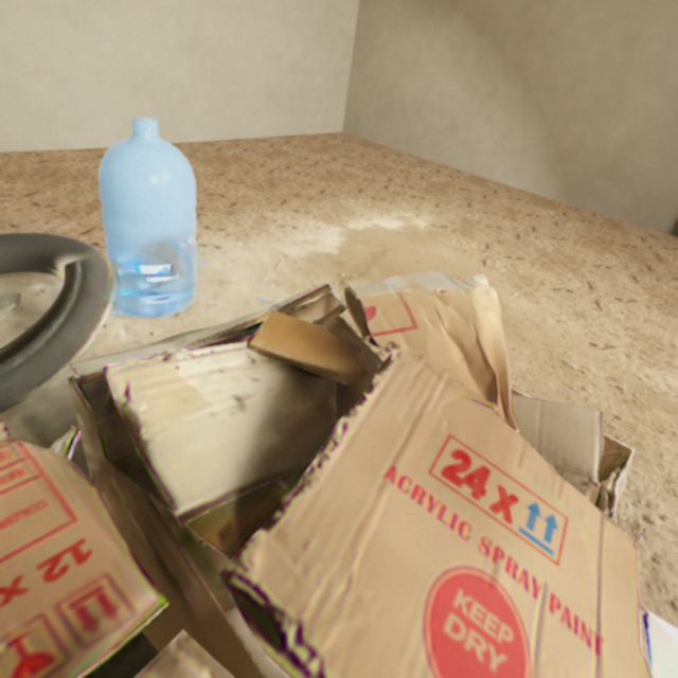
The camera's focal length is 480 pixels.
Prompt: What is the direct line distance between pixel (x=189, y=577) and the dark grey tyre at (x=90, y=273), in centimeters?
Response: 90.2

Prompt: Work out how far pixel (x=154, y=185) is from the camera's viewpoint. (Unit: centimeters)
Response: 108.6

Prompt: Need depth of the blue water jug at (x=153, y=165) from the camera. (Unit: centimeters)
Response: 108.0

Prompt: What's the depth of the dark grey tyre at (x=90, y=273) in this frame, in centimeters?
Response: 101.5

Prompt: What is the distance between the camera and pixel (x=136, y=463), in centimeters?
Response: 28.8

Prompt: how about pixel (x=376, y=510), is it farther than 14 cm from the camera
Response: Yes

